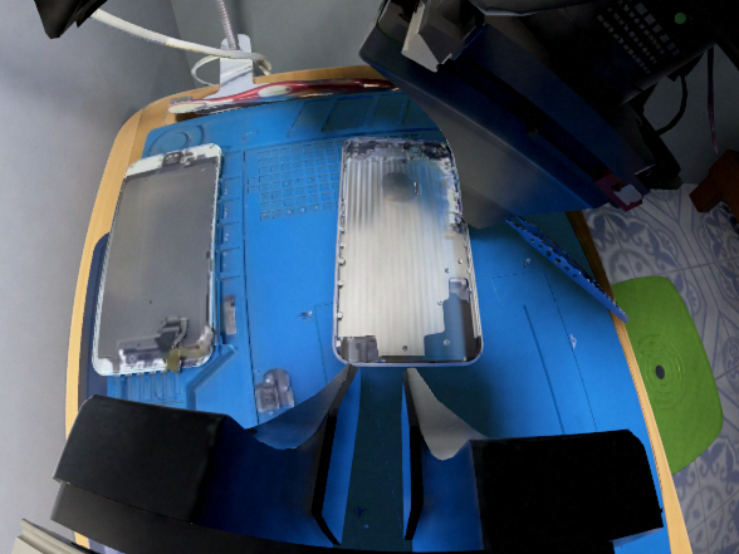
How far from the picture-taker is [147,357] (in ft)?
0.548

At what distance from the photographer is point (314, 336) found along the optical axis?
0.636ft

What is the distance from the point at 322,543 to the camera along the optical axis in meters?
0.085

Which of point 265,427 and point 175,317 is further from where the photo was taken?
point 175,317

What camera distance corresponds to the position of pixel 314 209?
0.233 metres

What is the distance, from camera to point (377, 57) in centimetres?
9.1

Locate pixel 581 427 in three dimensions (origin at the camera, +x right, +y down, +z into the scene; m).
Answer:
(0.116, 0.082, 0.175)

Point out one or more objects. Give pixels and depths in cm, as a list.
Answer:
- phone screen assembly [172,310]: 18.1 cm
- silver phone housing [385,275]: 20.9 cm

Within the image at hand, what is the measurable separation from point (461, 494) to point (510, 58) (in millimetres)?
86

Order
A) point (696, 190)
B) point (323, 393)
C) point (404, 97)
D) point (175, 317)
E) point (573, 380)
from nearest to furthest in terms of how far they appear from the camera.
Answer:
point (323, 393) < point (175, 317) < point (573, 380) < point (404, 97) < point (696, 190)

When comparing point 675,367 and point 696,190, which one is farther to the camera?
point 696,190

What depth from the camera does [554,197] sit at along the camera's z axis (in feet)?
0.433

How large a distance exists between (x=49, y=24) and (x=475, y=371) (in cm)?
20.1

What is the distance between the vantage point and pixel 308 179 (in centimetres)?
24.4

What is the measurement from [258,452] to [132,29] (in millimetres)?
205

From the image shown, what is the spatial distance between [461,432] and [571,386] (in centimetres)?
14.4

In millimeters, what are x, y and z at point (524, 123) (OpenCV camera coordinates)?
(45, -46, 100)

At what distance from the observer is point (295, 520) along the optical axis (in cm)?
6.0
